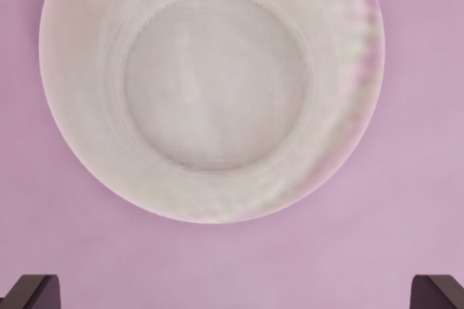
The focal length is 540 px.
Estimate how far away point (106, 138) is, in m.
0.15
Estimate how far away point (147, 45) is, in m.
0.14
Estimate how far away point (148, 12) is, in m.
0.14
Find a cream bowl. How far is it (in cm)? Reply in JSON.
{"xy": [150, 27], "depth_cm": 14.2}
